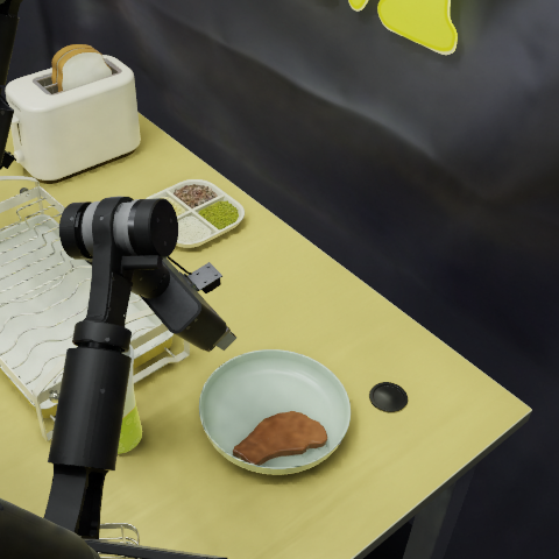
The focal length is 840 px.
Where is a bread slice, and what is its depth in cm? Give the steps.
Location: (92, 59)
Edges: (58, 73), (103, 58)
Span in pixels = √((103 − 58)² + (73 − 58)²) = 47 px
Real span ≈ 8.8 cm
Distance from the camera = focal length × real span ÷ span in pixels = 840 × 8.8 ÷ 47 = 157.3 cm
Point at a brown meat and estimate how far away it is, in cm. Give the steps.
Location: (285, 432)
Edges: (234, 448), (322, 425)
Span in pixels = √((322 − 234)² + (448 − 425)²) = 91 px
Real span ≈ 12.3 cm
Distance from the camera = focal length × real span ÷ span in pixels = 840 × 12.3 ÷ 91 = 113.5 cm
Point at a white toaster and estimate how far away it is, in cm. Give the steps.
Location: (48, 124)
Edges: (11, 136), (137, 104)
Span in pixels = √((137 − 11)² + (136 − 104)²) = 130 px
Real span ≈ 23.3 cm
Distance from the camera = focal length × real span ÷ span in pixels = 840 × 23.3 ÷ 130 = 150.6 cm
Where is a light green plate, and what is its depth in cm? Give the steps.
Location: (308, 383)
Edges: (199, 412), (350, 412)
Span in pixels = 350 − 199 = 151 px
Real span ≈ 20.4 cm
Distance from the camera = focal length × real span ÷ span in pixels = 840 × 20.4 ÷ 151 = 113.5 cm
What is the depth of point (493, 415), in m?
1.168
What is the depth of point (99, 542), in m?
0.707
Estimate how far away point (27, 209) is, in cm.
148.0
